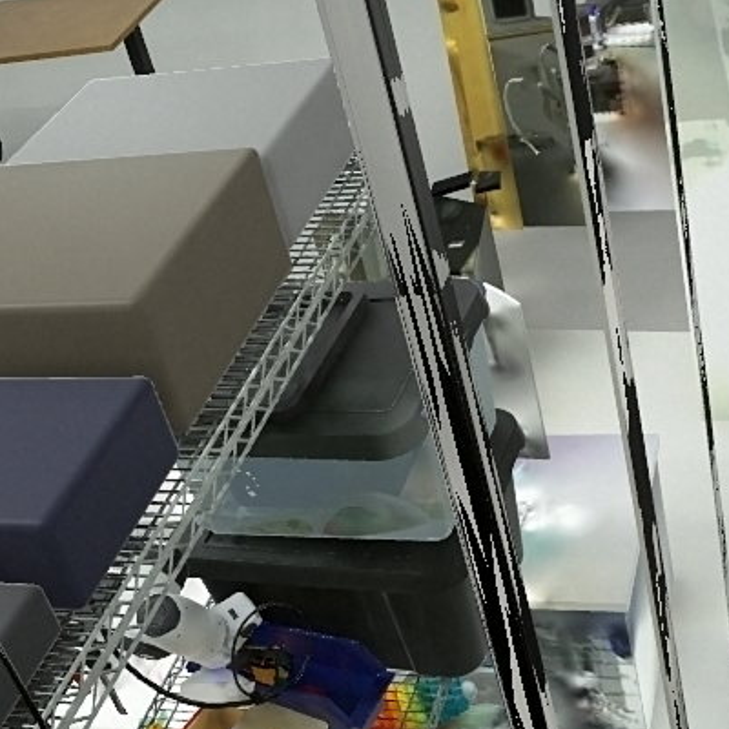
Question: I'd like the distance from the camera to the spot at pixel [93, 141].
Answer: 2.09 m

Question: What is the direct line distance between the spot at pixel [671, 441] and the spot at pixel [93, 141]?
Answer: 2.30 m

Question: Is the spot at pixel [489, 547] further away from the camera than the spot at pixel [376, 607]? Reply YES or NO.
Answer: NO

